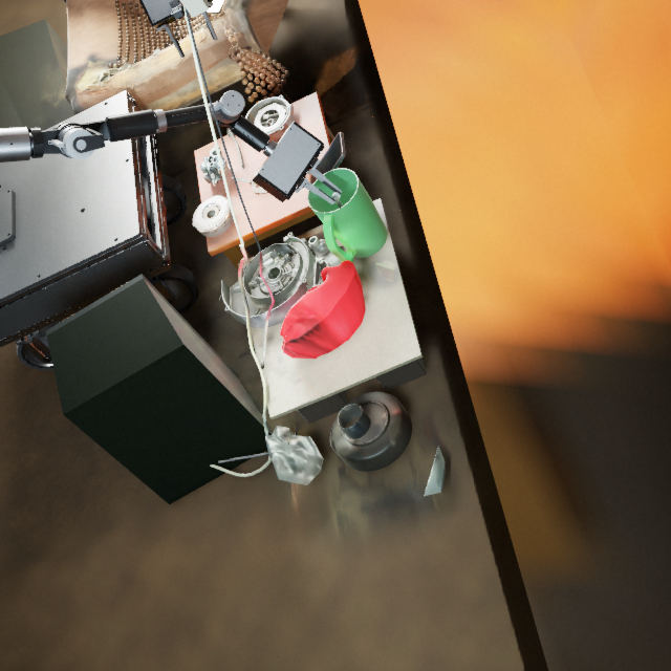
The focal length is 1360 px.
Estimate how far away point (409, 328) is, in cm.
292.4
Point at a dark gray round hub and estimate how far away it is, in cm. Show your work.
Position in the image: (354, 439)
Edges: (342, 460), (400, 402)
Span in the image = √((400 − 342)² + (460 − 402)²) = 82 px
Actual span ≈ 17.3 cm
Distance = focal length × actual span / span in the image = 1360 × 17.3 / 82 = 286.9 cm
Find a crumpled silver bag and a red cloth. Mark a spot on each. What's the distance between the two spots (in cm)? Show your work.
Crumpled silver bag: at (296, 466), depth ≈ 291.4 cm
Red cloth: at (320, 314), depth ≈ 290.1 cm
Offset across the image ≈ 32.9 cm
Depth offset = 291.4 − 290.1 = 1.3 cm
Straight-line distance = √(offset across the image² + depth offset²) = √(32.9² + 1.3²) = 32.9 cm
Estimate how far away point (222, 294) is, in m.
3.171
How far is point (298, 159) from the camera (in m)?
2.952
